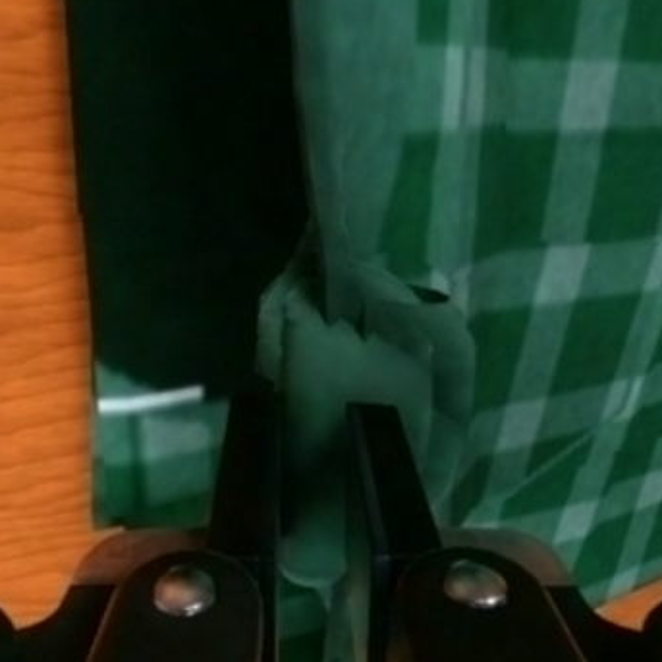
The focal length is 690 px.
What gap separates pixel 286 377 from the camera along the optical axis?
9.7 centimetres

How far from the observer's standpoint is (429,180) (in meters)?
0.12

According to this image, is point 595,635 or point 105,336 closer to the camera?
point 595,635

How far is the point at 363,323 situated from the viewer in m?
0.10

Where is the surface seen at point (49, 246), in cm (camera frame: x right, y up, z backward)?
(-5.3, 1.6, -12.7)

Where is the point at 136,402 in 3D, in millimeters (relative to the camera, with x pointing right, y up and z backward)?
(-39, -14, -137)

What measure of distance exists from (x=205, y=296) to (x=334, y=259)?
1.91 inches

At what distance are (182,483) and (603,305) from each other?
11.0 cm

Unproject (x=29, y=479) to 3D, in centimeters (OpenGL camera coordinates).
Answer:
(-6.3, -3.1, -14.2)

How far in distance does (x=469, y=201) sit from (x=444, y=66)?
2.7 centimetres

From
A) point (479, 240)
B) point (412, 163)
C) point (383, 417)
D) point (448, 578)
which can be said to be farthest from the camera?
point (479, 240)

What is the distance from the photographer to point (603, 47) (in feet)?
0.47

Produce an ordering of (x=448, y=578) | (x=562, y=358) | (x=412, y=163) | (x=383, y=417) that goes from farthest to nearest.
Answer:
(x=562, y=358) → (x=412, y=163) → (x=383, y=417) → (x=448, y=578)

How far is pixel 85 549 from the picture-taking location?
0.506 ft

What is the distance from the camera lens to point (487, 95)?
0.13m

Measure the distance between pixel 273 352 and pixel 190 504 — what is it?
0.07 metres

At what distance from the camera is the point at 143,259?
12.7cm

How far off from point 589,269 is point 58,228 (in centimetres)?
11.8

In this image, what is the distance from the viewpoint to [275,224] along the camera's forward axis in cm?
13.7

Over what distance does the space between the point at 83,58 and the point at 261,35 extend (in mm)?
31

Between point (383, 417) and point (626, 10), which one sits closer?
point (383, 417)

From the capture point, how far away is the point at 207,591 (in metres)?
0.05

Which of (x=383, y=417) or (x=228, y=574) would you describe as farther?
(x=383, y=417)
